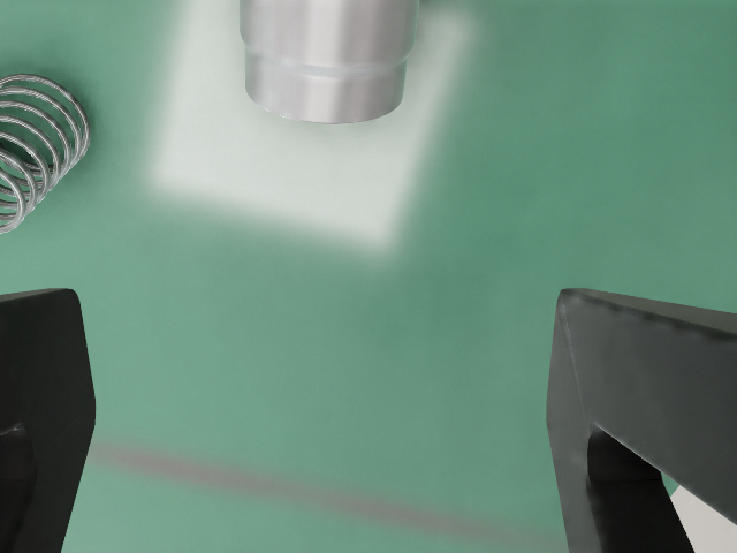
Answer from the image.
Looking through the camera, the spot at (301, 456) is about 19.8 cm away.
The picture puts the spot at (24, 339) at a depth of 6.5 cm.
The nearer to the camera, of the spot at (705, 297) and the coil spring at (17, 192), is the coil spring at (17, 192).
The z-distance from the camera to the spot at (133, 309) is 17.3 cm.
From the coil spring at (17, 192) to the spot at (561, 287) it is 10.1 cm.
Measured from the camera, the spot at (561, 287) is 16.8 cm away.
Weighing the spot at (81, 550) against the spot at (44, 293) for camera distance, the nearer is the spot at (44, 293).
